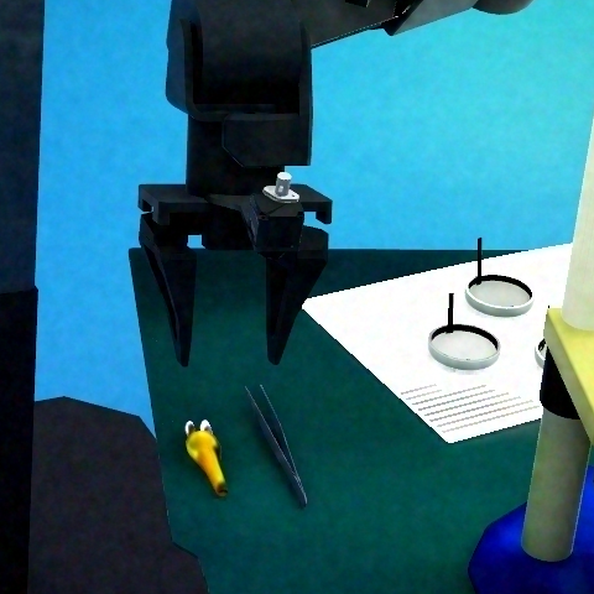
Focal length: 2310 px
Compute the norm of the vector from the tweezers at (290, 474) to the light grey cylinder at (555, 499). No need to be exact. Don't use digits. Seventeen centimetres
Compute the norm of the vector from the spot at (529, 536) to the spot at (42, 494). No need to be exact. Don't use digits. One hundred seven centimetres
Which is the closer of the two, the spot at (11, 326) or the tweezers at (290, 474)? The tweezers at (290, 474)
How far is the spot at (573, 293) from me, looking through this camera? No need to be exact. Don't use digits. One hundred twenty-three centimetres
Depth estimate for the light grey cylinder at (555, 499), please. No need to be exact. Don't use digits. One hundred twenty-nine centimetres
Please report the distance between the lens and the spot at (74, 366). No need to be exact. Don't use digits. Two hundred ninety-six centimetres
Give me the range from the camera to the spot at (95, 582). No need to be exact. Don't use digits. Two hundred nineteen centimetres
